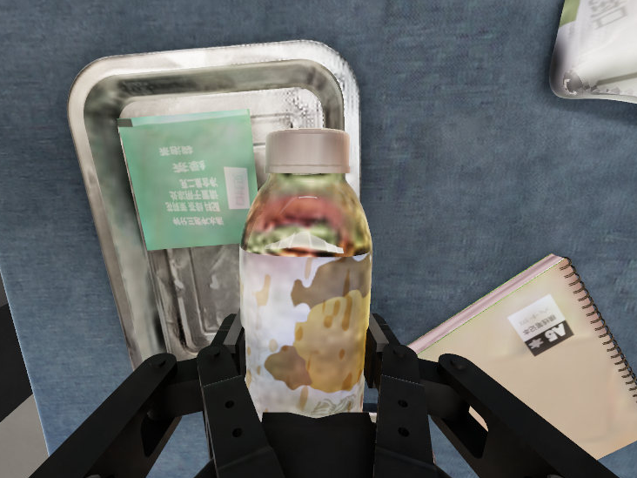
[request] What's the difference between how far the point at <103, 355> is and how far the point at <34, 245> is from the camera?
[A] 2.8 centimeters [B] 5.5 centimeters
[reply] [A]
[request] How far is the green packet at <175, 178> from me, looking through this camera?
[A] 6.6 centimeters [B] 10.8 centimeters [C] 17.8 centimeters
[reply] [C]
[request] Say the depth of the point at <93, 319>.
[A] 20.3 centimeters [B] 13.1 centimeters [C] 5.4 centimeters [D] 8.4 centimeters
[reply] [A]
[request] How far is it from the green packet at <175, 178> over to the point at <541, 233>?
[A] 27.6 centimeters [B] 43.2 centimeters [C] 17.6 centimeters [D] 67.6 centimeters
[reply] [A]
[request] How much further away from here is the point at <270, 80> than the point at <325, 377>?
[A] 6.0 centimeters [B] 3.7 centimeters
[reply] [A]
[request] Judge whether the point at <541, 233> lies more than 50 centimeters away from the camera.
[A] No [B] Yes
[reply] [A]
